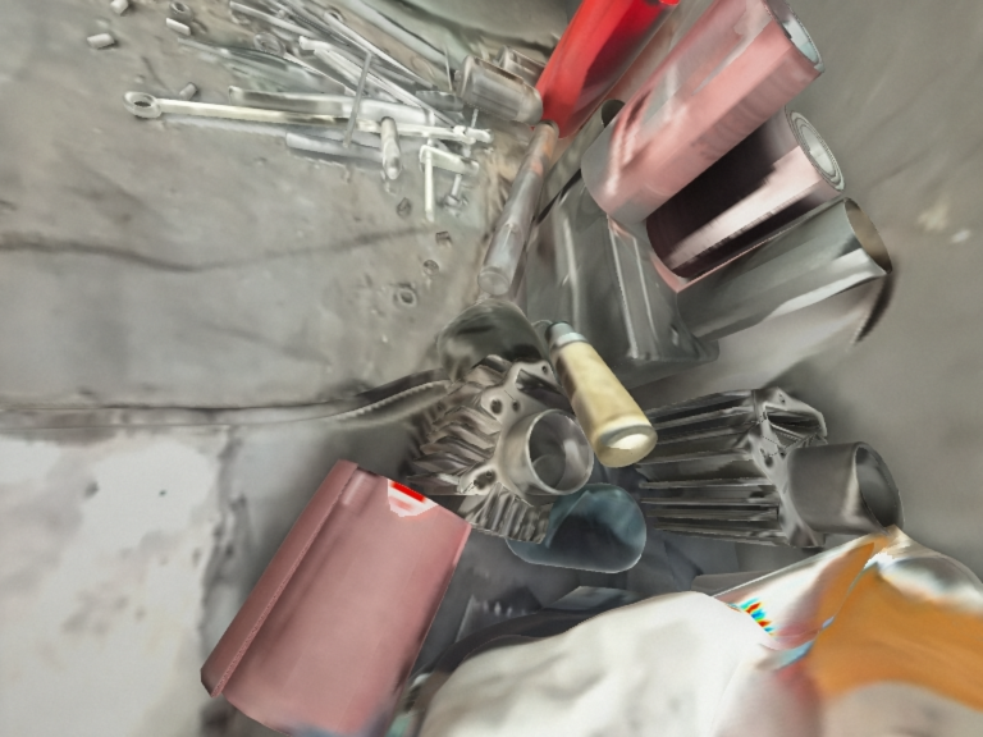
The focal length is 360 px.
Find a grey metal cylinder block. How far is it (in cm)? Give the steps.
Pixel: (763, 439)
Opposite edges: (761, 387), (773, 546)
Apparent size = √((773 − 761)² + (546 − 387)²) = 159 px
True size ≈ 8.3 cm
Distance from the camera = focal length × true size / apparent size = 360 × 8.3 / 159 = 18.8 cm
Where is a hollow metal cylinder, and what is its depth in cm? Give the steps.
Pixel: (791, 269)
Opposite edges: (763, 241), (797, 309)
Apparent size = √((797 − 763)² + (309 − 241)²) = 76 px
True size ≈ 5.0 cm
Distance from the camera = focal length × true size / apparent size = 360 × 5.0 / 76 = 23.7 cm
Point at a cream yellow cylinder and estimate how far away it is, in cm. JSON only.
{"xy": [615, 434], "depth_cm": 19.0}
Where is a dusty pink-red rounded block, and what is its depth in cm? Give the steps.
Pixel: (364, 637)
Opposite edges: (265, 569), (419, 650)
Apparent size = √((419 − 265)² + (650 − 569)²) = 174 px
True size ≈ 8.6 cm
Distance from the camera = focal length × true size / apparent size = 360 × 8.6 / 174 = 17.8 cm
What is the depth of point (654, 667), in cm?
14.5
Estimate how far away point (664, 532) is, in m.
0.238
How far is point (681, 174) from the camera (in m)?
0.247
